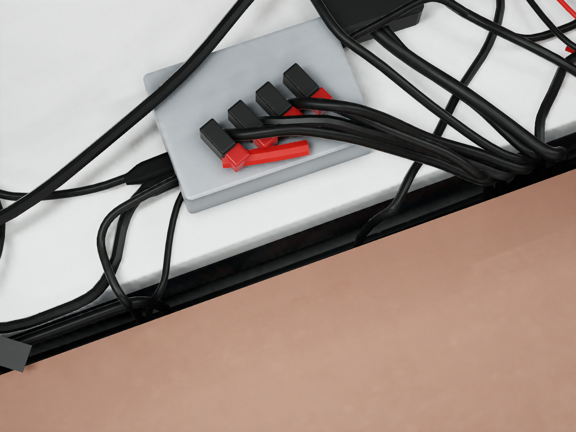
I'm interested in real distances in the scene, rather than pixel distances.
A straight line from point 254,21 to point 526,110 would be 133 mm long.
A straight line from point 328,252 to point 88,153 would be 163 mm long.
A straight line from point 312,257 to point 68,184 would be 147 mm long.
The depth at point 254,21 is 668 mm.
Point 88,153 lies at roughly 620 mm from the camera.
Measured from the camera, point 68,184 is 645 mm away.
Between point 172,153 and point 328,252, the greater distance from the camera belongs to point 328,252.
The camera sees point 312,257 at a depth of 734 mm.
